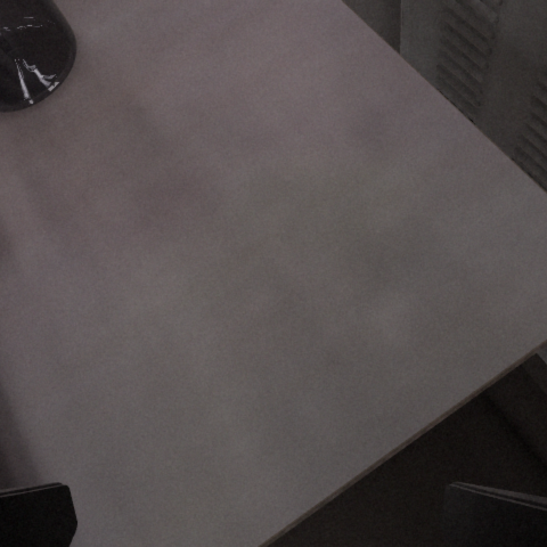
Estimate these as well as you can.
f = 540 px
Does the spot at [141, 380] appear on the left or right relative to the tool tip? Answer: Left
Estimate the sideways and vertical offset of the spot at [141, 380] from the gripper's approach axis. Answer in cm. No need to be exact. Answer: Left: 6 cm, down: 5 cm
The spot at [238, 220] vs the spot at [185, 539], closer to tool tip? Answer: The spot at [185, 539]
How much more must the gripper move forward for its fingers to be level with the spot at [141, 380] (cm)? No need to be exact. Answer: Roughly 11 cm
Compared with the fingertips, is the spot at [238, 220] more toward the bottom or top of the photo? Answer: Top
